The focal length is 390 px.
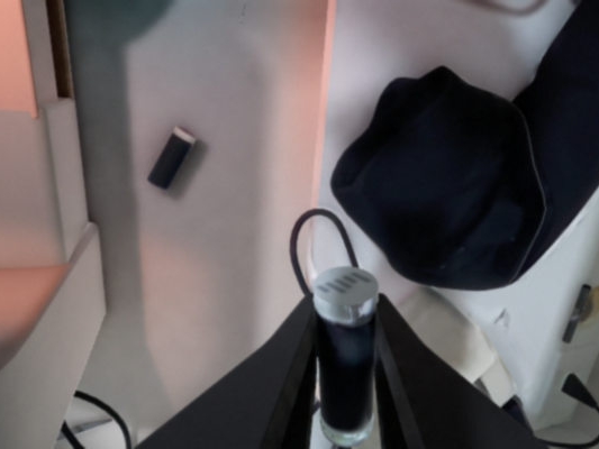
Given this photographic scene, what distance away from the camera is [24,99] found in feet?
0.769

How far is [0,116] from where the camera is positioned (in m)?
0.234

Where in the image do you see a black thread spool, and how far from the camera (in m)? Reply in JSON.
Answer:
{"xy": [335, 323], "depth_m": 0.100}

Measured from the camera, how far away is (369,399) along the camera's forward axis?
4.64 inches

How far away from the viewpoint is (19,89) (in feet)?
0.761

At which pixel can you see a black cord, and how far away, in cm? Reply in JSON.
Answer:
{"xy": [303, 290], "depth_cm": 32.0}

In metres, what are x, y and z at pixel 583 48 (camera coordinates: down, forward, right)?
(-0.146, 0.311, 0.237)

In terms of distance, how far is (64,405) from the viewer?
0.873ft

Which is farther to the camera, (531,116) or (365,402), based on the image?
(531,116)

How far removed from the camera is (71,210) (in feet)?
0.966

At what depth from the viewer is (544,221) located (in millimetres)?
338

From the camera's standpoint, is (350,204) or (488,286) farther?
(488,286)

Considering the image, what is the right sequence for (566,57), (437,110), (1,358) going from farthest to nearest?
(566,57)
(437,110)
(1,358)

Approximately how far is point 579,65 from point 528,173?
10.8 cm

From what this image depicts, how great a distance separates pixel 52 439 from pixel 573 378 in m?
0.611

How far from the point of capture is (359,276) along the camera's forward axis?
4.23 inches

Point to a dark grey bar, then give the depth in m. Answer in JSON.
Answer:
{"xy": [569, 333], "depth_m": 0.489}

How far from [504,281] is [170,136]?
1.051 feet

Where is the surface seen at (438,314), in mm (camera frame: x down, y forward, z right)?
(86, 361, 132)

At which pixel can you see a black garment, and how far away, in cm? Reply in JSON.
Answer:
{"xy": [430, 207], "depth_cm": 29.3}

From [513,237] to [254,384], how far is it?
30.6 cm
